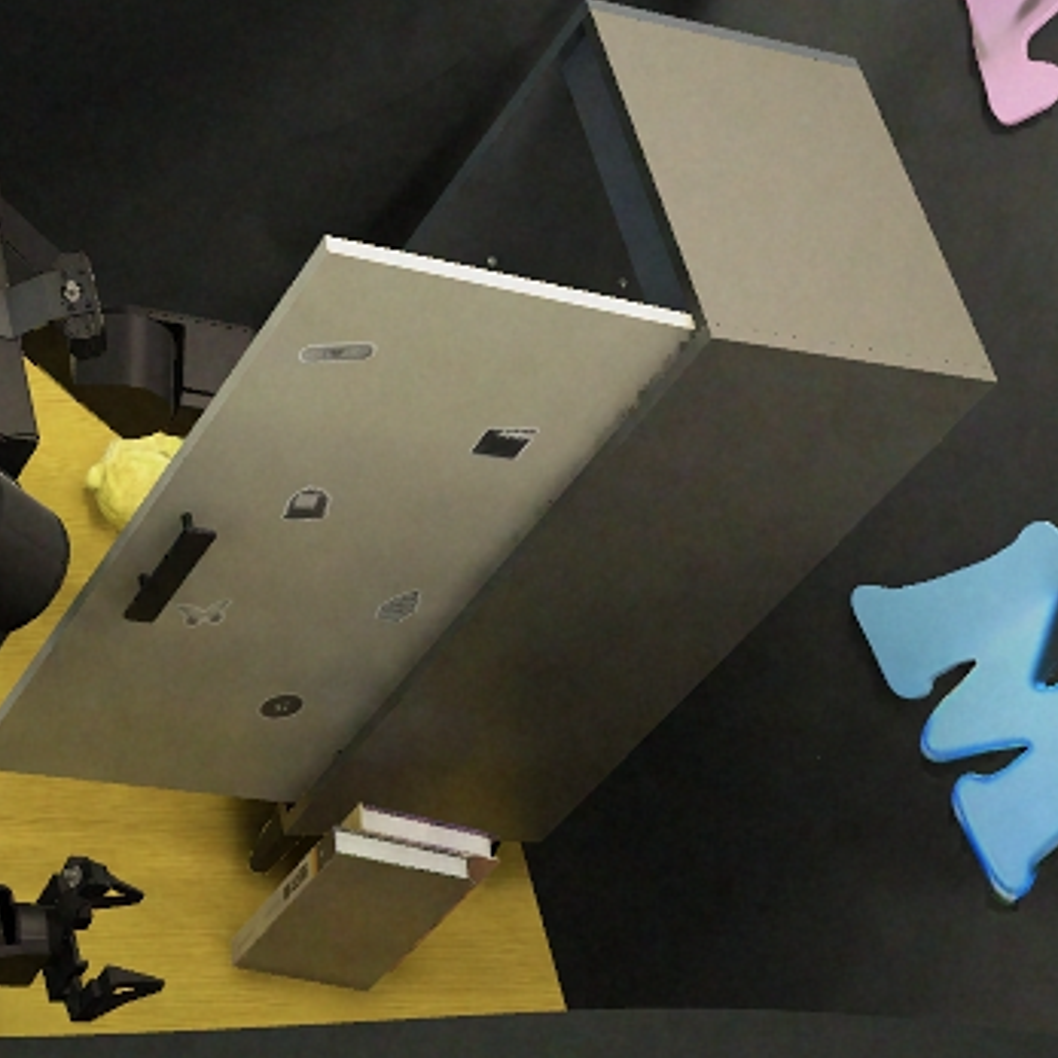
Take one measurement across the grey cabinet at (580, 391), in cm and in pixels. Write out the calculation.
True size ≈ 96.3 cm
Endpoints: (183, 789), (874, 97)
Size in the image = √((874 − 183)² + (789 − 97)²) = 978 px
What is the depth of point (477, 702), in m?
2.778
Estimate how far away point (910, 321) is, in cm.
251.4
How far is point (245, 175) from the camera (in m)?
3.724
